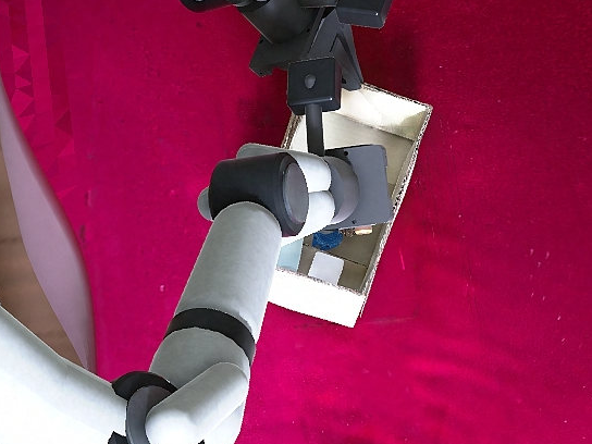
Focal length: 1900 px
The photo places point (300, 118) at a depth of 5.7 feet.
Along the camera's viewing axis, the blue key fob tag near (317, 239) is 5.7 feet out.
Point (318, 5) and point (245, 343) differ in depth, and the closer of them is point (245, 343).
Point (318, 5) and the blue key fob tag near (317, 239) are 0.7 feet apart.
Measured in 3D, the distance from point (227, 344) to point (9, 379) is 0.7 feet.
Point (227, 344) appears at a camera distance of 4.2 feet.
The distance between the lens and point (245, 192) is 4.6 feet.
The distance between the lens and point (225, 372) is 4.1 feet.
